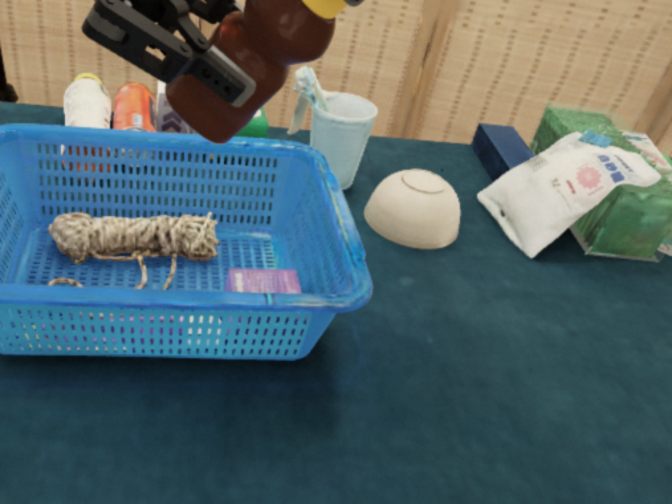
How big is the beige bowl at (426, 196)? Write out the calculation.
Physical span ≈ 11.1 cm
Edges: (364, 209), (459, 209)
Apparent span = 459 − 364 = 95 px
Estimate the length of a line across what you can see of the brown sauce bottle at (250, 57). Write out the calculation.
Physical span ≈ 5.5 cm
Edges: (219, 23), (279, 89)
Apparent span = √((279 − 219)² + (89 − 23)²) = 89 px
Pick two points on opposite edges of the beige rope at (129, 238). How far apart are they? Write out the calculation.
Physical span ≈ 16.3 cm
Edges: (53, 238), (216, 238)
Apparent span = 216 − 53 = 163 px
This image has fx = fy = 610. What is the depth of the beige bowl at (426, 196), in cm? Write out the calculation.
Distance = focal length × physical span / apparent span = 610 × 11.1 / 95 = 71.3 cm
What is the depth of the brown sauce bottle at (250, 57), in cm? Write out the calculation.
Distance = focal length × physical span / apparent span = 610 × 5.5 / 89 = 37.7 cm
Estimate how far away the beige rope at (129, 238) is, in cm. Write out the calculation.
Distance = focal length × physical span / apparent span = 610 × 16.3 / 163 = 61.0 cm
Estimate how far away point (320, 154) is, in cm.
64.9
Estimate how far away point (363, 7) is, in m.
1.30
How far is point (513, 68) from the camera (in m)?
1.32
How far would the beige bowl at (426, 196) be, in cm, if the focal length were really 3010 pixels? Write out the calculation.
Distance = focal length × physical span / apparent span = 3010 × 11.1 / 95 = 351.7 cm
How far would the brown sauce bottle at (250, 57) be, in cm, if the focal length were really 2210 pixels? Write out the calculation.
Distance = focal length × physical span / apparent span = 2210 × 5.5 / 89 = 136.6 cm
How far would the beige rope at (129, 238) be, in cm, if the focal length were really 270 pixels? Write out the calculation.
Distance = focal length × physical span / apparent span = 270 × 16.3 / 163 = 27.0 cm
